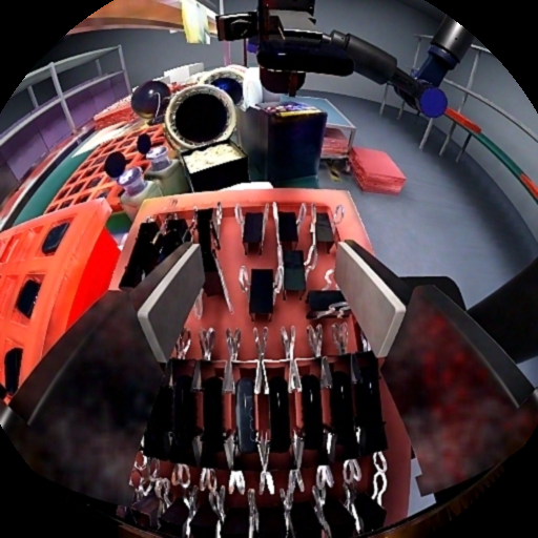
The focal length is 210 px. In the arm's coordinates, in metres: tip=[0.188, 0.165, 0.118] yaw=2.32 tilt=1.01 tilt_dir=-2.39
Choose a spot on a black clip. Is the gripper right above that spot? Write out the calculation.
Black clip: at (324, 232)
Going straight down, the gripper lands at: (268, 305)
Gap right in the image ~ 0.045 m
Gap up in the image ~ 0.060 m
Image right, in the arm's axes = (cos(yaw), sin(yaw)) = (cos(2.32), sin(2.32)) = (-0.681, 0.732)
Image up, in the arm's axes = (-sin(yaw), cos(yaw)) = (-0.732, -0.681)
Move = gap right * image right + gap up * image up = 0.045 * (-0.681, 0.732) + 0.060 * (-0.732, -0.681) = (-0.075, -0.008) m
Goal = tip + move = (0.188, 0.165) + (-0.075, -0.008) = (0.113, 0.157) m
Distance to move = sqrt((-0.075)**2 + (-0.008)**2) = 0.075 m
Lined up (within 0.02 m)? 0.075 >= 0.02, so no
